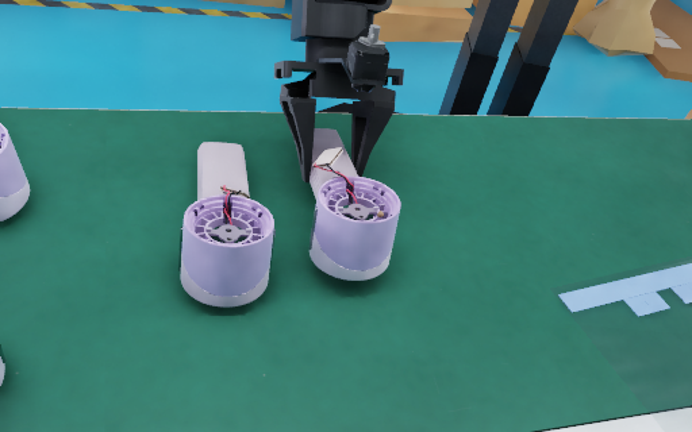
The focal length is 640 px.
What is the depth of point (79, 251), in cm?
49.2
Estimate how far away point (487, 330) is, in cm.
51.2
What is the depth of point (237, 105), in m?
1.913
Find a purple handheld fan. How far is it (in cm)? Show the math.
Pixel: (352, 209)
Opposite edges: (316, 204), (399, 205)
Size in the image = √((399 − 316)² + (205 − 204)²) = 83 px
True size ≈ 6.5 cm
Distance from the camera = focal length × true size / size in the image = 640 × 6.5 / 83 = 50.1 cm
